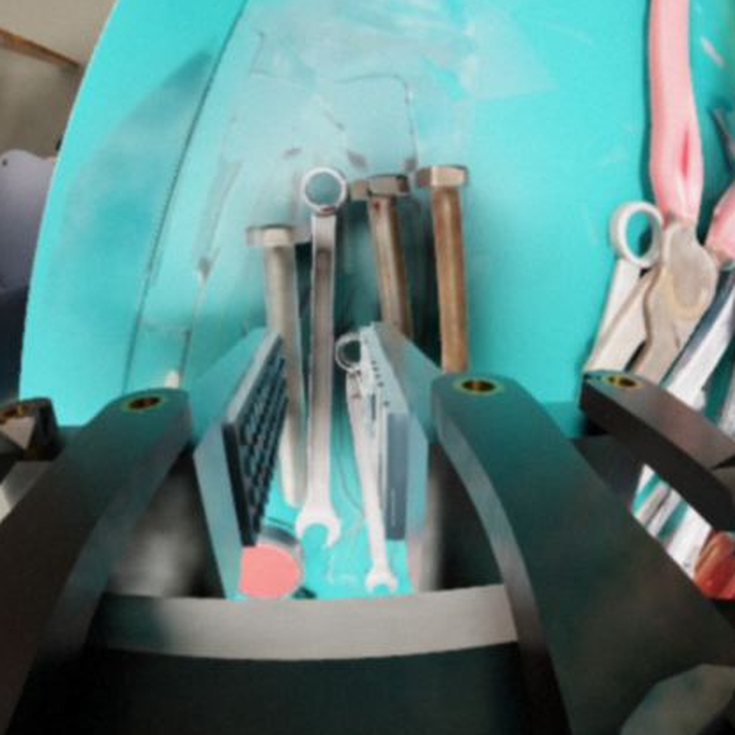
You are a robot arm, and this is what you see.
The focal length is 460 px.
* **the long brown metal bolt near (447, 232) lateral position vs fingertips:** Right by 4 centimeters
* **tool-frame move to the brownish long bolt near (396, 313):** Right by 2 centimeters, then up by 1 centimeter, then forward by 2 centimeters
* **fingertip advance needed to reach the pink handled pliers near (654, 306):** 2 centimeters
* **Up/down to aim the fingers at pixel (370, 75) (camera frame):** Up
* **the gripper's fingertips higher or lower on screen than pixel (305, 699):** Higher
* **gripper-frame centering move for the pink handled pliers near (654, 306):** Right by 11 centimeters, then up by 2 centimeters
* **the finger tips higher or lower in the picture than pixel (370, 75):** Lower
